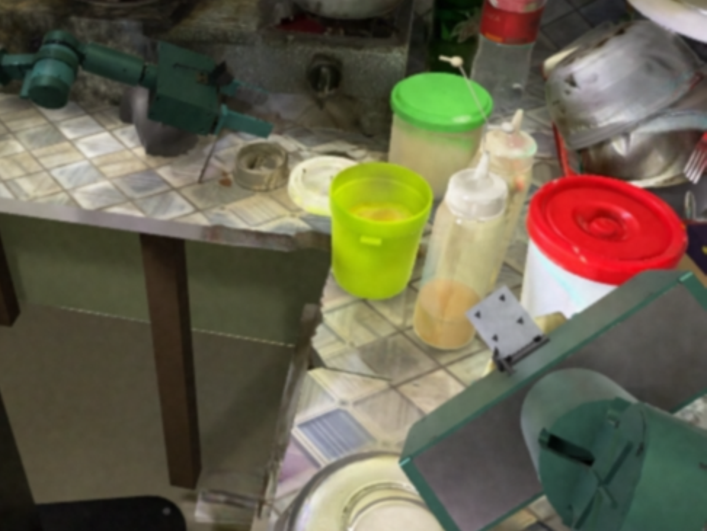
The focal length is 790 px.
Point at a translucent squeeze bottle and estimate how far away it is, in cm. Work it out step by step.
Pixel: (474, 250)
Endpoints: (423, 269), (488, 284)
Size in pixels = √((488 - 423)² + (284 - 269)²) = 67 px
Real size ≈ 7.2 cm
Distance from the camera = focal length · real size / size in pixels = 790 · 7.2 / 67 = 84.9 cm
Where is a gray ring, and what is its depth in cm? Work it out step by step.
Pixel: (281, 172)
Endpoints: (234, 167), (287, 167)
Size in pixels = 287 - 234 = 53 px
Real size ≈ 7.9 cm
Distance from the camera = focal length · real size / size in pixels = 790 · 7.9 / 53 = 117.8 cm
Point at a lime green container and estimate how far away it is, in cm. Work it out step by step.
Pixel: (364, 229)
Endpoints: (381, 162), (381, 299)
Size in pixels = 299 - 162 = 137 px
Real size ≈ 17.1 cm
Distance from the camera = focal length · real size / size in pixels = 790 · 17.1 / 137 = 98.6 cm
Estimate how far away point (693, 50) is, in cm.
99.7
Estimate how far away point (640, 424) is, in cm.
20.4
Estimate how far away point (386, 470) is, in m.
0.567
